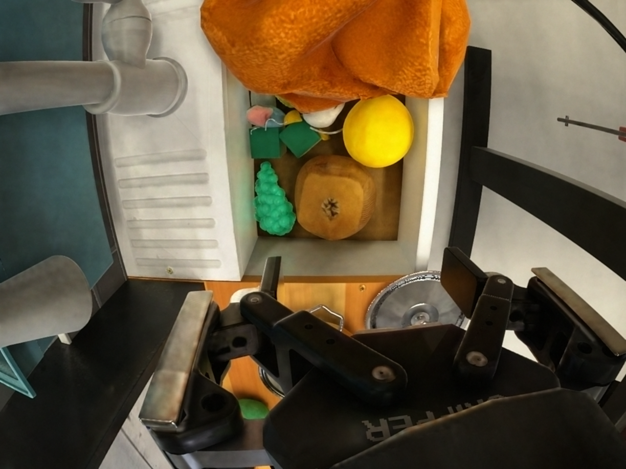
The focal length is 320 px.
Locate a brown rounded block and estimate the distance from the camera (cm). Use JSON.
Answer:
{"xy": [334, 183], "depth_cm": 26.4}

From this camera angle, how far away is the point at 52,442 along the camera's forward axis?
0.340ft

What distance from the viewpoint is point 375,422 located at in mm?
63

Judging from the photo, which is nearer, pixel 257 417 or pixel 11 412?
pixel 11 412

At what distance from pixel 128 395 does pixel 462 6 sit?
337 millimetres

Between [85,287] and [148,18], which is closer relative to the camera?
[85,287]

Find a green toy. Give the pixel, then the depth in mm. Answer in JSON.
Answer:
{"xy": [267, 213], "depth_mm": 312}

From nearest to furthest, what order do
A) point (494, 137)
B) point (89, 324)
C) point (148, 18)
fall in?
point (148, 18) → point (89, 324) → point (494, 137)

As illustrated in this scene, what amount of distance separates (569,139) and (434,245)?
0.552 meters

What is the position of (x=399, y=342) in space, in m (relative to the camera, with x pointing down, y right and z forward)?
(0.032, 0.026, 0.089)

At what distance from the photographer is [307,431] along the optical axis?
0.202 ft

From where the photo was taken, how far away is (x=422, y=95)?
0.206 m

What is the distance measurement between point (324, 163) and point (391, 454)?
24.7cm

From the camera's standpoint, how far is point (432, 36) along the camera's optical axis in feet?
0.570

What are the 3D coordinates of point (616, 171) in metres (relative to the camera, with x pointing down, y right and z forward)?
(-0.219, 1.050, 0.731)

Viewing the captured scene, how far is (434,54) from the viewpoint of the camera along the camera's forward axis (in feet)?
0.581

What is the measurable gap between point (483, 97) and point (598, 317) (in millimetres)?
772

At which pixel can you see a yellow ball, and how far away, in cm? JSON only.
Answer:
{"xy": [368, 138], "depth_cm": 24.0}

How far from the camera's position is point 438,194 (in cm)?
80.9

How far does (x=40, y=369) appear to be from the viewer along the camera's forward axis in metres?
0.149
